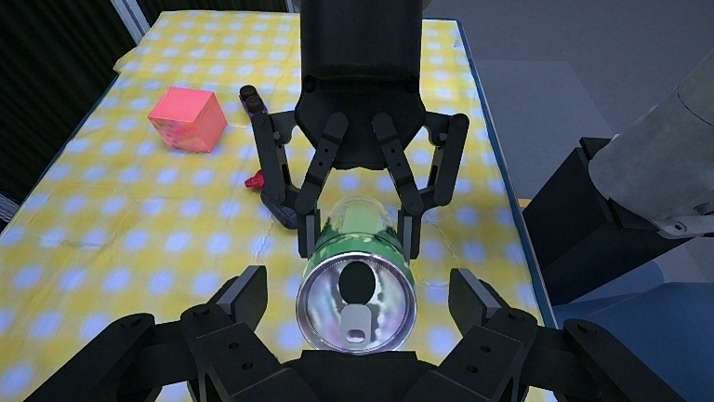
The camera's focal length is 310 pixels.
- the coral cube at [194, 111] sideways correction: Left by 0.237 meters
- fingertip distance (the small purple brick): 0.442 meters
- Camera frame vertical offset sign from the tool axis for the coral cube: Up
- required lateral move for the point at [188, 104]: Left
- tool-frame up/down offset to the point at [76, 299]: Down by 0.115 meters
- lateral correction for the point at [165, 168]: Left
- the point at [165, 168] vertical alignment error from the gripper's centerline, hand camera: Up by 0.024 meters
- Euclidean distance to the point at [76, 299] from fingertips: 0.399 meters
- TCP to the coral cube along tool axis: 0.329 meters
